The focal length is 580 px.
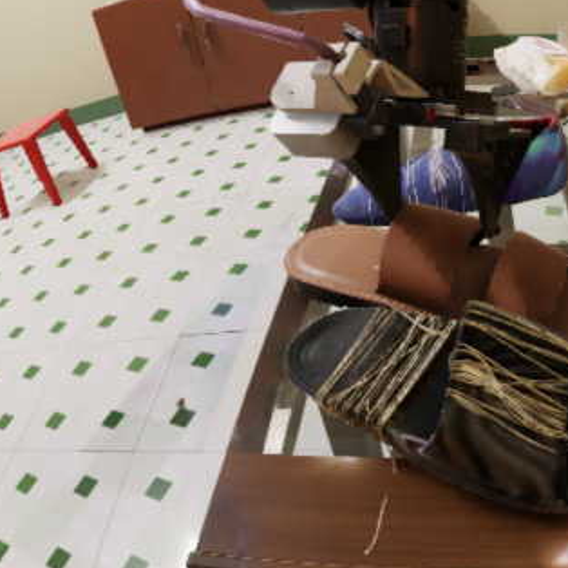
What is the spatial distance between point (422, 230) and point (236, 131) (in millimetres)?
1854

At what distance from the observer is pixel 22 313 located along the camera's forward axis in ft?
4.852

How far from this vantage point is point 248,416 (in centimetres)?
38.2

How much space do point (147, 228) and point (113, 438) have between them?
0.789 m

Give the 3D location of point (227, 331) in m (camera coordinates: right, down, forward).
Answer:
(-0.117, 0.096, 1.176)

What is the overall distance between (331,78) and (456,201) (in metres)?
0.295

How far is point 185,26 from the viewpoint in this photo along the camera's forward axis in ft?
6.810

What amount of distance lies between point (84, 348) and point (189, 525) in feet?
1.928

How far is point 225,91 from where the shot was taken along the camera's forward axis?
222.2cm

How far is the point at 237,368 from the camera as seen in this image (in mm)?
1079

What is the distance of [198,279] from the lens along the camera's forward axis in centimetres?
136.5

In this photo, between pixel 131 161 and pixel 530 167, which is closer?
pixel 530 167

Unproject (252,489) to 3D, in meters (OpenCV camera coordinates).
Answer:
(-0.021, 0.123, 0.333)

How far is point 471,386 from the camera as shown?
0.858 feet

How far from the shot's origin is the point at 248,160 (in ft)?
6.179

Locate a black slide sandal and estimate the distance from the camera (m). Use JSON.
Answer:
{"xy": [487, 435], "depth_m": 0.258}

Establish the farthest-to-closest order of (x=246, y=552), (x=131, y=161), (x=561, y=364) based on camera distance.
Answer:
(x=131, y=161) > (x=246, y=552) > (x=561, y=364)
